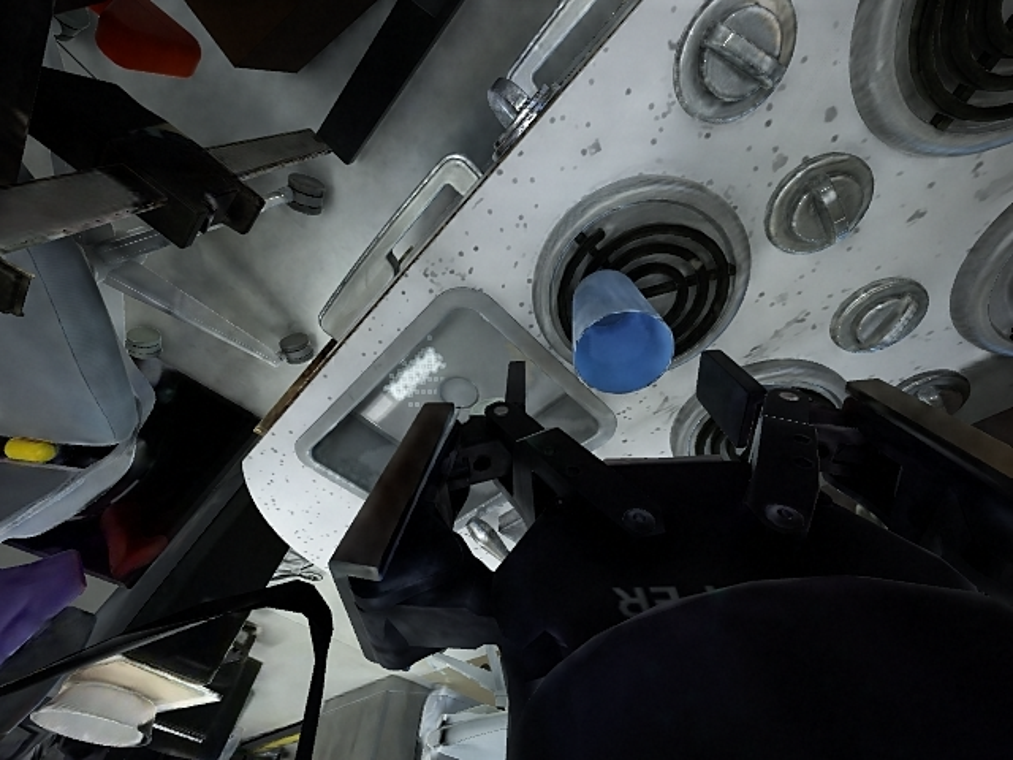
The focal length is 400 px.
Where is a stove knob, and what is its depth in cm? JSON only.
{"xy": [866, 328], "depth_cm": 25.7}
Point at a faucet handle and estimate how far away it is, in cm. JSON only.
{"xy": [483, 532], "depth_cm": 37.7}
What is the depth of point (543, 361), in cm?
29.6
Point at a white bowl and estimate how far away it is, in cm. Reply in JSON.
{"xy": [105, 710], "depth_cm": 79.2}
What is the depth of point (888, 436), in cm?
9.9
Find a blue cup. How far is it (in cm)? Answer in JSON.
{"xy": [624, 349], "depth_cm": 23.3}
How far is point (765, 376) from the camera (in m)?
0.282
